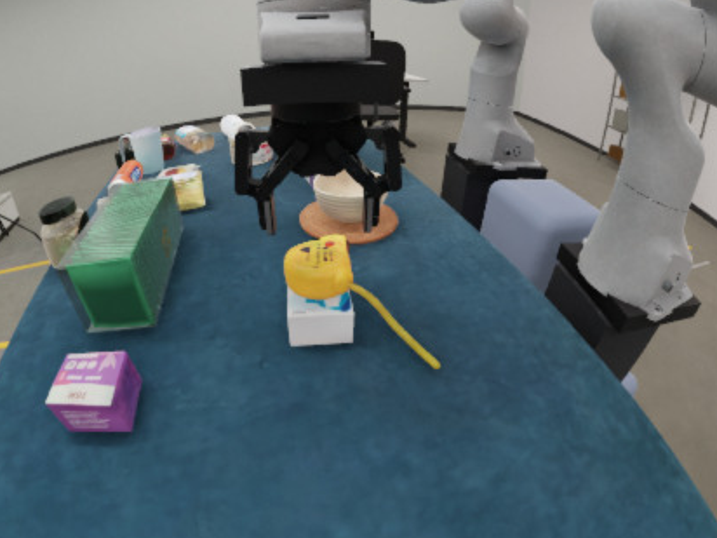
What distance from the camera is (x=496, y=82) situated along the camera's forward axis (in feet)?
2.32

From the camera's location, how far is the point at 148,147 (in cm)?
74.3

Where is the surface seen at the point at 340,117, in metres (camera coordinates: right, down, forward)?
(-0.012, -0.114, 0.266)

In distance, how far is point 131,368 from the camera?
29.1cm

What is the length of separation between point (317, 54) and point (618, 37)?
34.4 cm

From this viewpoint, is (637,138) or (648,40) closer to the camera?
(648,40)

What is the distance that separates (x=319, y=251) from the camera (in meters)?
0.37

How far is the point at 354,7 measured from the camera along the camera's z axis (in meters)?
0.22

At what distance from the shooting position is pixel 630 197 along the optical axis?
1.215ft

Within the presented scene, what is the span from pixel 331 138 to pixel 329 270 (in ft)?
0.40

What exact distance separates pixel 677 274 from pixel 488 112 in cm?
52.4

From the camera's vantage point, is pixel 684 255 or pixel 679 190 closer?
pixel 679 190

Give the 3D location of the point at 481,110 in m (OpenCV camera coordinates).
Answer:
(0.279, -0.354, 0.757)

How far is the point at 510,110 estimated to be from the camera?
29.66 inches

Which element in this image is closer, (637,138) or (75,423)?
(75,423)

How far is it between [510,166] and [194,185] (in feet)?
2.20

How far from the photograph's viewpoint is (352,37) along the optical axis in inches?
7.35
